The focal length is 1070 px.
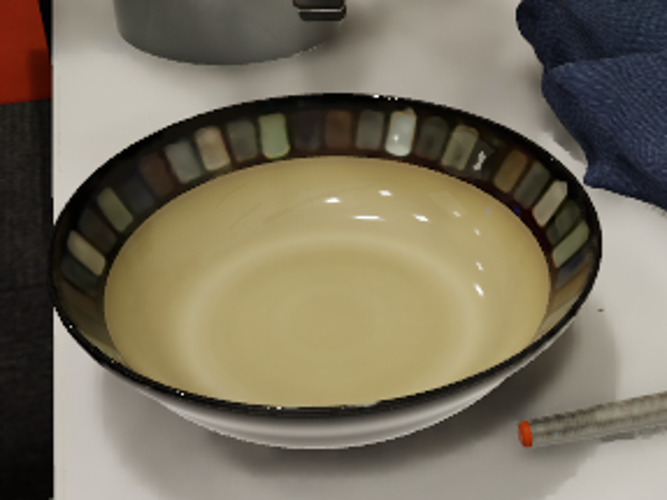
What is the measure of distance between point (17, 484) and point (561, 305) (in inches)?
42.36

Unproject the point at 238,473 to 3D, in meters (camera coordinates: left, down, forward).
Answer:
(0.033, 0.078, 0.380)

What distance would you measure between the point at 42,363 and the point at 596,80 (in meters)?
1.12

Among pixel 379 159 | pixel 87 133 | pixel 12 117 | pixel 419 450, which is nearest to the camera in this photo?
pixel 419 450

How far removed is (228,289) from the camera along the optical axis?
0.44m

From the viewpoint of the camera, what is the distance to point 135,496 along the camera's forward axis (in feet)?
1.23

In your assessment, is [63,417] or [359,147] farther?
[359,147]

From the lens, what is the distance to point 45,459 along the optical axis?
1.35 m

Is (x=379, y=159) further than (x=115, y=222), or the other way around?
(x=379, y=159)

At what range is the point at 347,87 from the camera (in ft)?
2.01

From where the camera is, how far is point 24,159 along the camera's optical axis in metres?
1.92

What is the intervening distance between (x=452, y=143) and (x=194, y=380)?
15.4 cm

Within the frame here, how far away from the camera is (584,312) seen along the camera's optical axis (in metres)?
0.44

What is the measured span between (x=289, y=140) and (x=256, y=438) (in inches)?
6.58

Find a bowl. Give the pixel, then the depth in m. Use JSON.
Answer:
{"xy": [300, 245], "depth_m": 0.466}

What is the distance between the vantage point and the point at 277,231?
1.543 feet

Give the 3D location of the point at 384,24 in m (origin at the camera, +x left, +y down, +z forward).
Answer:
(-0.033, -0.146, 0.683)

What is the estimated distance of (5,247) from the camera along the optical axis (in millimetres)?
1709
